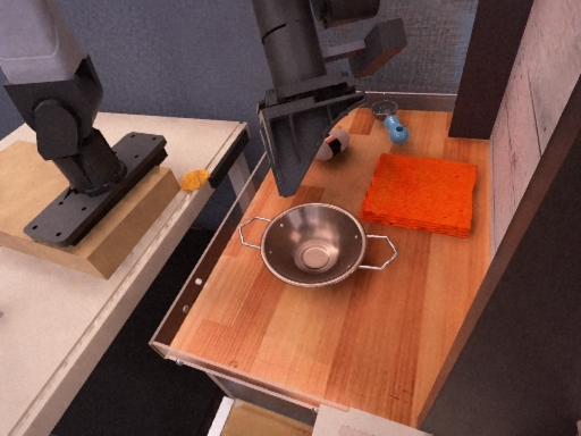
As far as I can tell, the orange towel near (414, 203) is 14.5 in from the camera.
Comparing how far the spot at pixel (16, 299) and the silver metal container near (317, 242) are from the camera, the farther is the spot at pixel (16, 299).
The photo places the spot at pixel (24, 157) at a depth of 21.3 in.
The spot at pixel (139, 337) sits 29.6 in from the camera.
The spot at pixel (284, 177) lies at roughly 13.5 in from the camera.
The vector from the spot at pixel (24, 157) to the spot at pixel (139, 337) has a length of 16.6 in.
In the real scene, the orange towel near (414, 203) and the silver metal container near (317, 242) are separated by 4.4 in, point to point.
